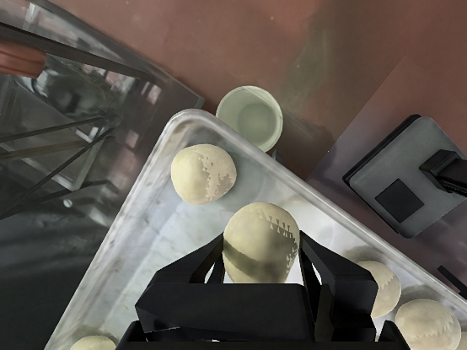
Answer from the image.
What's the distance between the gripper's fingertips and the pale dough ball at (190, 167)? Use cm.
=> 8.5 centimeters
